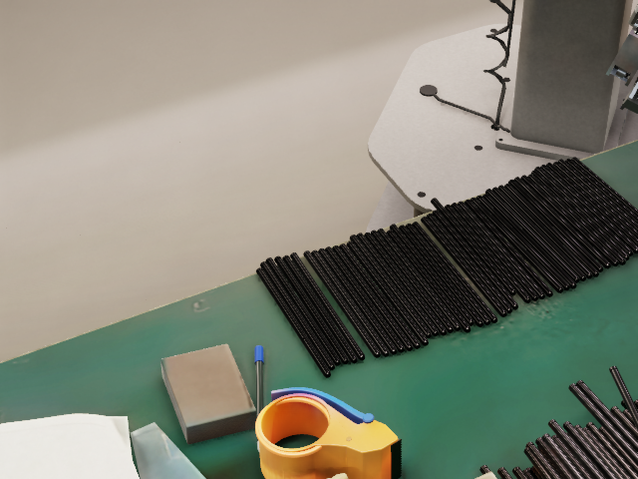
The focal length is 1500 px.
- Camera-to-surface at [10, 372] range? A rough figure will do. Write numbers in words.
- One hundred fifty centimetres
- Is it the dark rod @ [576, 390] or the surface at [201, 45] that's farther from the camera?
- The surface at [201, 45]
- What distance is the brown block @ [202, 375] from the camera at? A rough figure will do. Write numbers in words.
- One hundred forty-six centimetres
- How far would I have to move to get from the brown block @ [202, 375] to the dark rod @ [576, 390] in a straight line? A rough figure will do. Write numbers in words.
- Thirty-six centimetres
- What depth would a depth sensor at the camera report for the surface at [114, 276]? A rough figure will do. Write numbers in words.
- Two hundred sixty-five centimetres
- Which object, the surface at [161, 165] or the surface at [92, 396], has more distance to the camera?
- The surface at [161, 165]
